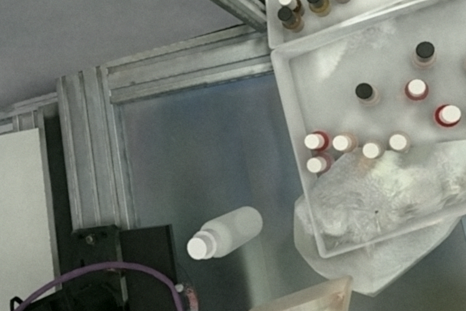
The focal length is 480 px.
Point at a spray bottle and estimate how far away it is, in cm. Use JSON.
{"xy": [229, 227], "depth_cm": 44.3}
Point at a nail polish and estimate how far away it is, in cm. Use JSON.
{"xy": [320, 8], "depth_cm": 49.3}
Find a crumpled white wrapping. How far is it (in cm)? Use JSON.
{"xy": [366, 179], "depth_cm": 45.3}
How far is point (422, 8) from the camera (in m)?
0.477
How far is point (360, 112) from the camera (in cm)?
49.4
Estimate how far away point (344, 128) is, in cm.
50.0
